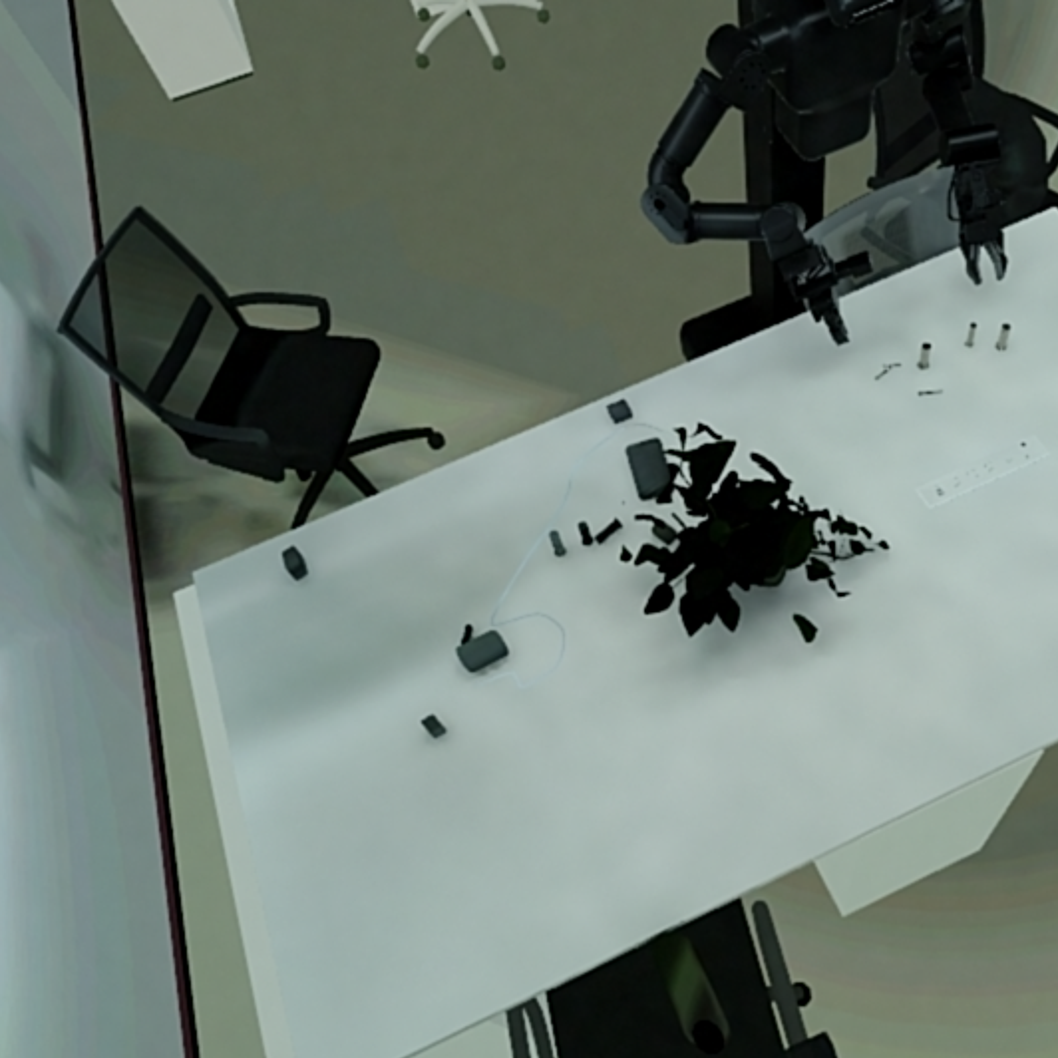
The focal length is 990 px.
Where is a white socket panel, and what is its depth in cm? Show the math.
Pixel: (943, 490)
Endpoints: (921, 499), (1041, 444)
Size in pixels = √((1041 − 921)² + (499 − 444)²) = 132 px
True size ≈ 29.3 cm
Depth = focal length × true size / size in pixels = 990 × 29.3 / 132 = 219.8 cm
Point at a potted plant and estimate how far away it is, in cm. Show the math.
Pixel: (774, 545)
Endpoints: (707, 624), (781, 475)
Size in pixels = √((781 − 707)² + (624 − 475)²) = 166 px
True size ≈ 32.6 cm
Depth = focal length × true size / size in pixels = 990 × 32.6 / 166 = 194.4 cm
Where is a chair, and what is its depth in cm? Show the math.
Pixel: (273, 402)
Endpoints: (185, 445), (315, 296)
Size in pixels = √((315 − 185)² + (445 − 296)²) = 198 px
True size ≈ 55.4 cm
Depth = focal length × true size / size in pixels = 990 × 55.4 / 198 = 277.0 cm
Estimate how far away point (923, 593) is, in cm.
199.2
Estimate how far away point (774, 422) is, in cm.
225.0
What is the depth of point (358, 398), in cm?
281.6
